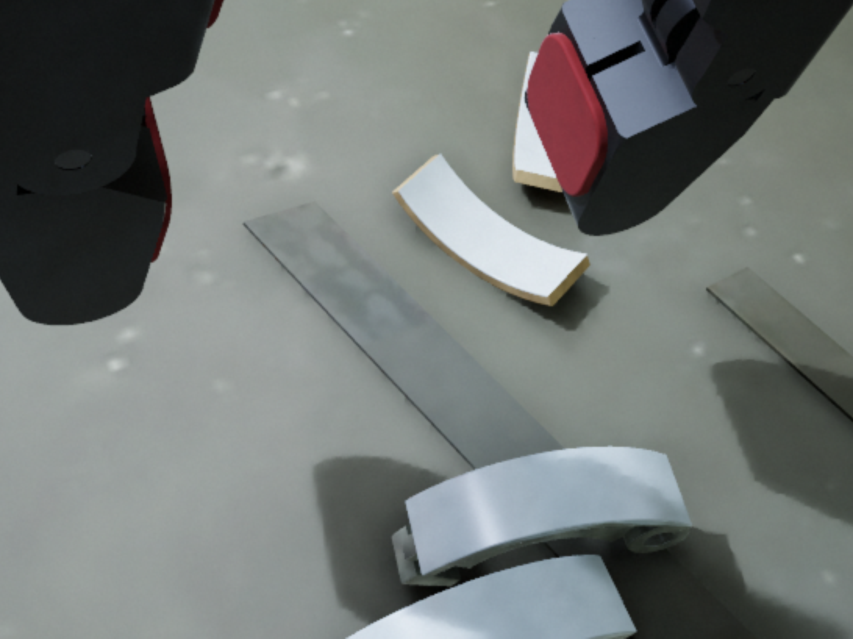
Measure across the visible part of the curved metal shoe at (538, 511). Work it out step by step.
Real size ≈ 7.5 cm
Edges: (392, 536), (677, 488)
Size in the image = √((677 - 392)² + (536 - 488)²) = 289 px
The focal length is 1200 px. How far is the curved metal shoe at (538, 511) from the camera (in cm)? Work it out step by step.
Depth = focal length × real size / size in the image = 1200 × 7.5 / 289 = 31.1 cm
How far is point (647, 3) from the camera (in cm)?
25.4
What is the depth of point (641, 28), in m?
0.263
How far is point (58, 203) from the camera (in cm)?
21.2
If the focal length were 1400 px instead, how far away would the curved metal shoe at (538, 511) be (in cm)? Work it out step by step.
Depth = focal length × real size / size in the image = 1400 × 7.5 / 289 = 36.3 cm
